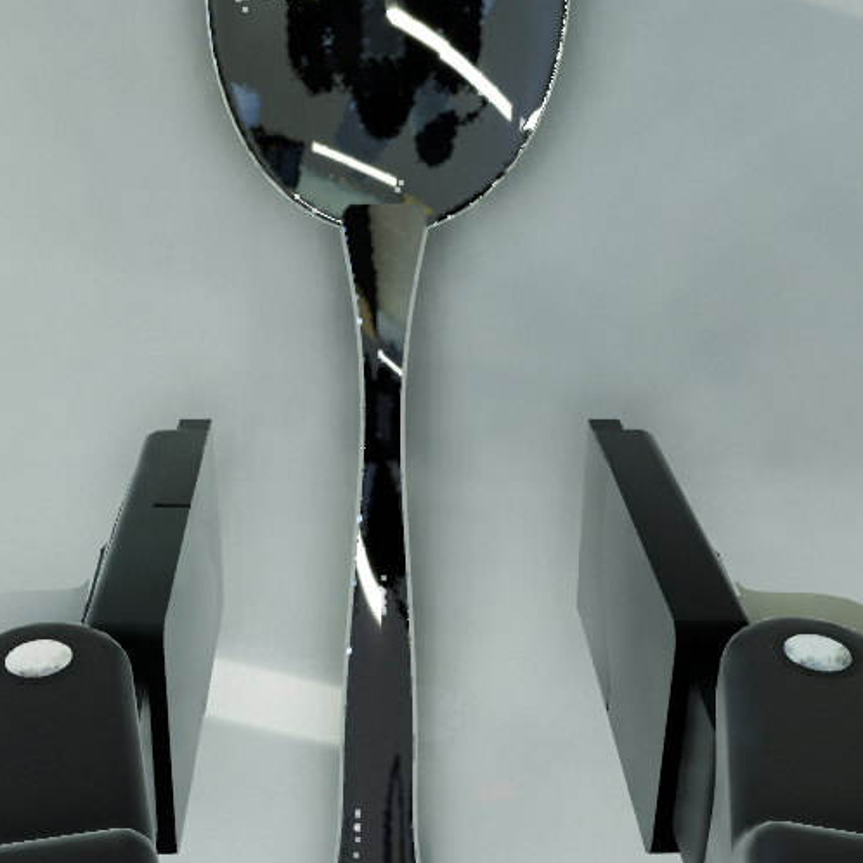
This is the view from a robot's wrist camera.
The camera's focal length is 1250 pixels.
Input: In the wrist cam view, is the silver spoon at (399,122) up or down from where the gripper points, and by how much in centimeters? Reply in plain English.
Output: 3.5 cm up relative to the gripper axis.
Input: Q: Based on the wrist camera image, which vertical direction must the end effector shift to point directly at point (113,309)? Reply in plain English.
Output: Go up.
Input: From the tips of the fingers, how far forward along the approach axis is the silver spoon at (399,122) in centimeters? Reply in plain English.
Output: About 2.2 cm along the axis.
Input: Give the sideways, vertical and forward/back distances from the fingertips to point (64,366). (Unit: centimeters) Reply in plain English.
Output: Move the gripper 3.9 cm left, 0.7 cm up and 2.2 cm forward.
